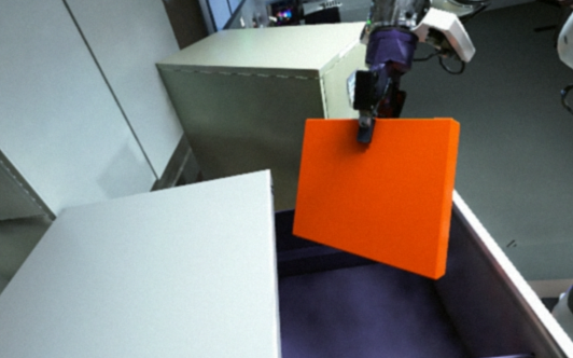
From where the picture was taken, pixel [366, 98] is about 18.0 inches away.
The camera's distance to the orange box at [387, 180] comes out to 18.7 inches.
Measured point to point, pixel [526, 328] and the orange box at [387, 180] are 9.3 inches apart.
